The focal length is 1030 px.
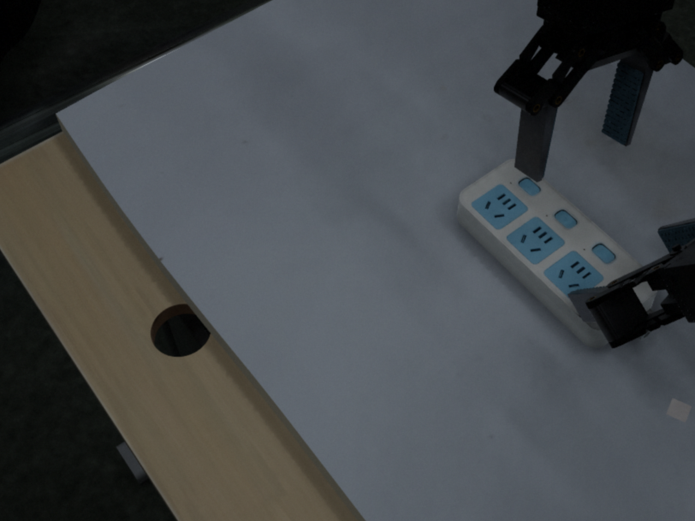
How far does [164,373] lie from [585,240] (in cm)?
34.6

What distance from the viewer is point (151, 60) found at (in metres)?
1.82

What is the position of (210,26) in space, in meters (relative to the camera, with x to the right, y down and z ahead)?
(-0.248, -0.426, 1.862)

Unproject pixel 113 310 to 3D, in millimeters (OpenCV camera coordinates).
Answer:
(-191, 41, 842)

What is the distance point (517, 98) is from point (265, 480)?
0.33m

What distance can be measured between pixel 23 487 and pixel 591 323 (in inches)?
36.96

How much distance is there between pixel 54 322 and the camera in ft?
2.75

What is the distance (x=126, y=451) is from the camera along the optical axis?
1.40 m

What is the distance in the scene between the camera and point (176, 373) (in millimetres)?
809

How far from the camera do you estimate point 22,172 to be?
36.39 inches

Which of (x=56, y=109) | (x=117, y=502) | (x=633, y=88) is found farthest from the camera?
(x=56, y=109)

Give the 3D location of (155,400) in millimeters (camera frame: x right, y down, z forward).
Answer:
(-148, 108, 797)

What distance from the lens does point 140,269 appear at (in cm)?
86.4

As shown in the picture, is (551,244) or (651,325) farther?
(551,244)

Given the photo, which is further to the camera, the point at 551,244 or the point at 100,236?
the point at 100,236

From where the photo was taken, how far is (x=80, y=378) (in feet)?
4.93

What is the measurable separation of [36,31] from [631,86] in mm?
1427

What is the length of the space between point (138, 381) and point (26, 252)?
0.17 m

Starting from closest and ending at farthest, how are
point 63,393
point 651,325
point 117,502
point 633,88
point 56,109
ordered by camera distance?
1. point 651,325
2. point 633,88
3. point 117,502
4. point 63,393
5. point 56,109

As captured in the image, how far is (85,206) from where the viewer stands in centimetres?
90.1

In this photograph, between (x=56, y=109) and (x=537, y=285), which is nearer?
(x=537, y=285)

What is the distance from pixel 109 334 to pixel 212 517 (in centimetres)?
17.9

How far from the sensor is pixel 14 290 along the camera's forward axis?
1.59 m
